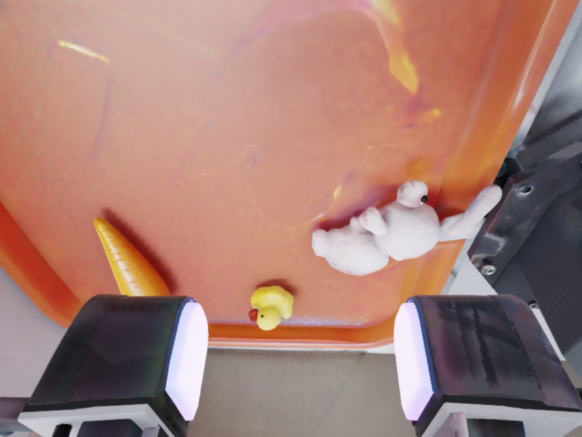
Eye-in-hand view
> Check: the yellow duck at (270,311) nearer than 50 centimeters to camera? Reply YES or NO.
YES
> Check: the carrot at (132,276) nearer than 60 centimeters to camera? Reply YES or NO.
YES
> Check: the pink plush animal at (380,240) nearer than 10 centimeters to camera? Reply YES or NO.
NO
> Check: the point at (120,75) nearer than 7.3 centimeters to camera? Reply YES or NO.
NO
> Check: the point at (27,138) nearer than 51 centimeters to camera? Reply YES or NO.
YES
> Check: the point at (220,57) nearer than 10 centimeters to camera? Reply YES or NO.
NO
